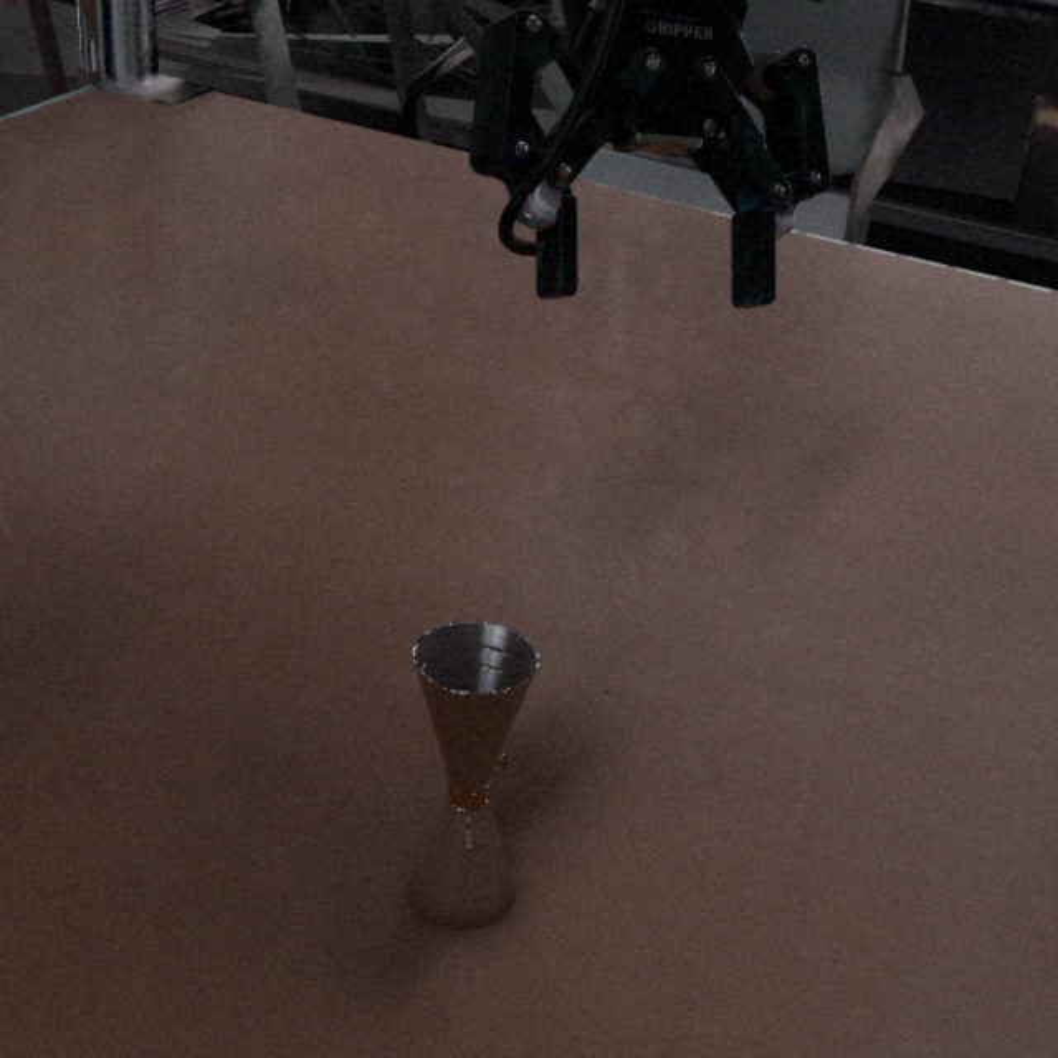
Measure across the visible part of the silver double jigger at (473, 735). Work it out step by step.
Physical span ~ 12.4 cm
Edges: (470, 928), (476, 621)
Span in the image = sqrt((476 - 470)**2 + (928 - 621)**2) = 307 px
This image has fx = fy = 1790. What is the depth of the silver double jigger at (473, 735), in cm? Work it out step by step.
Depth = focal length * physical span / span in the image = 1790 * 12.4 / 307 = 72.3 cm
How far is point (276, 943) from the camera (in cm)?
69.7
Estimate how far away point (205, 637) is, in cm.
87.2
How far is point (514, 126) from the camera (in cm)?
65.7
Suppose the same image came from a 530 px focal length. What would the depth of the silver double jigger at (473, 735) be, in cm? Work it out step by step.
Depth = focal length * physical span / span in the image = 530 * 12.4 / 307 = 21.4 cm
